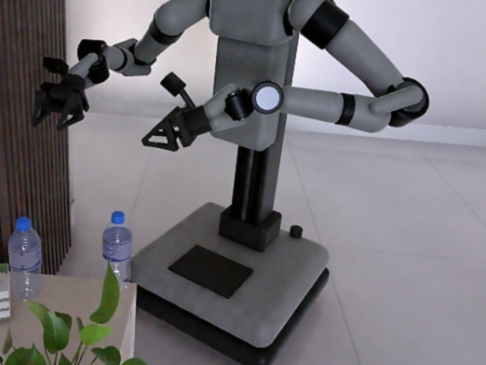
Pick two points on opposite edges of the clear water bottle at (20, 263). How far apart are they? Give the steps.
Actual size ≈ 6.7 cm
Endpoints: (9, 264), (41, 262)
Size in the image = √((41 - 9)² + (264 - 262)²) = 32 px
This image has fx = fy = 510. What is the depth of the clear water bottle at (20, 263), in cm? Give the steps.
Distance = focal length × actual size / size in the image = 510 × 6.7 / 32 = 106.8 cm
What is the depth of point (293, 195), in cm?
229.7
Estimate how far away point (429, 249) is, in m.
1.96
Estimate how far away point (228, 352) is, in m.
1.32
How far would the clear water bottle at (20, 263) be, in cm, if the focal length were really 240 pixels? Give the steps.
Distance = focal length × actual size / size in the image = 240 × 6.7 / 32 = 50.2 cm
